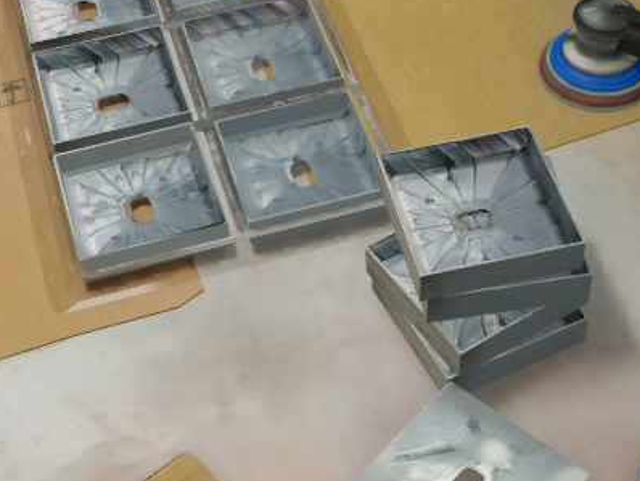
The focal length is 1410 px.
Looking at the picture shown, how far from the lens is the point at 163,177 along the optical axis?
1.29 m

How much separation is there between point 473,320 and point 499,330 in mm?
43

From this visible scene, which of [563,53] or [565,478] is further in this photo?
[563,53]

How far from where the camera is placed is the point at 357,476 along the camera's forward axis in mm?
1061

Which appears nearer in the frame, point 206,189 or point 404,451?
point 404,451

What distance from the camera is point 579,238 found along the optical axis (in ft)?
3.56

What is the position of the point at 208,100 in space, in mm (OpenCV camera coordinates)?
(-105, -131, 1317)

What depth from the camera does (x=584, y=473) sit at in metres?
1.06

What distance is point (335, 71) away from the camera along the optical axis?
1354 millimetres

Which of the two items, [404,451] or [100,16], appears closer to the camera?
[404,451]

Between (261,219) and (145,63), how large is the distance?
0.870 ft

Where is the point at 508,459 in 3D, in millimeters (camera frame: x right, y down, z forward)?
(142, 164, 1066)

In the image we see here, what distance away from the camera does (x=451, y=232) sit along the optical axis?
3.691ft

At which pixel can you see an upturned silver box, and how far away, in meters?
(430,444), 1.077 meters

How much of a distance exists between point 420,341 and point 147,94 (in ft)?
1.32

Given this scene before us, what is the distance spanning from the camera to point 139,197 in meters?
1.28

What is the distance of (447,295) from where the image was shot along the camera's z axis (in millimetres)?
1087

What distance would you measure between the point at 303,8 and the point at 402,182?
0.33 m
